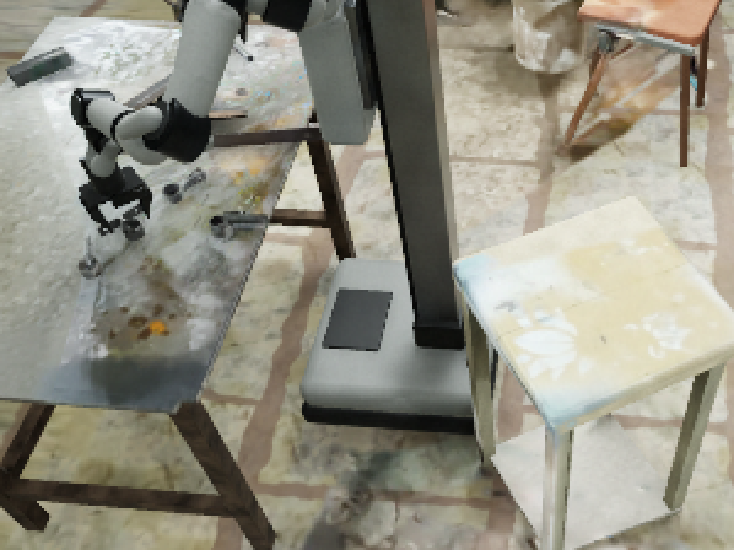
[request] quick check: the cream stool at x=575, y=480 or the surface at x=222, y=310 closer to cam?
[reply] the surface at x=222, y=310
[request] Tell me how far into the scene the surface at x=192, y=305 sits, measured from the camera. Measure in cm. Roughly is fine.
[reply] 164 cm
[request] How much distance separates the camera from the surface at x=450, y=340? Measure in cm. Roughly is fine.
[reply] 215 cm
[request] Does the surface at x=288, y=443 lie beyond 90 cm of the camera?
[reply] yes
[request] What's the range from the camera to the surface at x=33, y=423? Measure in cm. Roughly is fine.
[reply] 223 cm
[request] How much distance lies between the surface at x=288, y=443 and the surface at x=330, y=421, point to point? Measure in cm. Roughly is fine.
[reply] 15 cm
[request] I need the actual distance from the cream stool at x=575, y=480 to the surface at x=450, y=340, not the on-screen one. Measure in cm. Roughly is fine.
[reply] 47 cm
